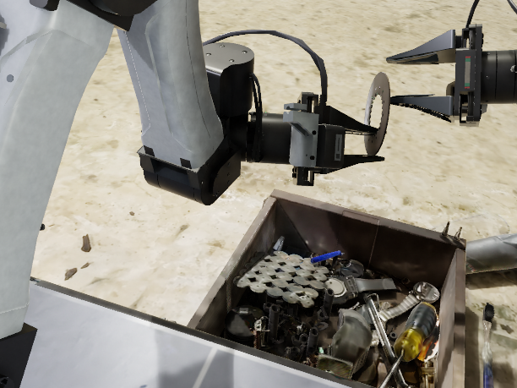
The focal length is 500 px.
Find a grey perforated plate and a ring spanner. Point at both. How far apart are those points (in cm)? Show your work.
Grey perforated plate: at (301, 281), depth ≈ 66.9 cm
Ring spanner: at (381, 334), depth ≈ 64.2 cm
Difference across the image ≈ 12.1 cm
Depth difference = 66.9 − 64.2 = 2.7 cm
Total distance = √(difference across the image² + depth difference²) = √(12.1² + 2.7²) = 12.4 cm
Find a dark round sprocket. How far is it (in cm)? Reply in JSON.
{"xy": [383, 89], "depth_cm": 54.9}
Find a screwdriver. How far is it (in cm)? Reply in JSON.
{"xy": [419, 324], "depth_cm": 64.8}
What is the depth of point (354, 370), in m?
0.603
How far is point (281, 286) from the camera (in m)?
0.643
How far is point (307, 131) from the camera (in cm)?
47.1
